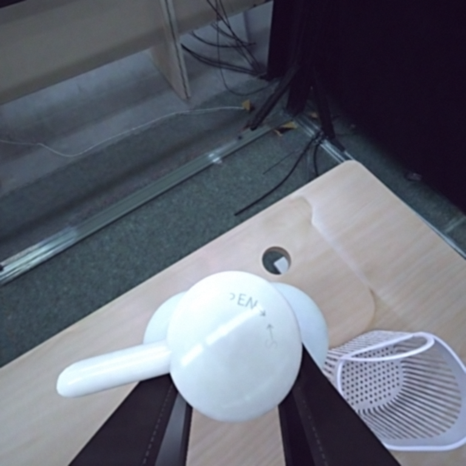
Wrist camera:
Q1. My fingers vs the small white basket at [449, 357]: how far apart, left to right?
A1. Right 237 millimeters.

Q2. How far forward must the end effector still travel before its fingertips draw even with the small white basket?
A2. 72 millimeters.

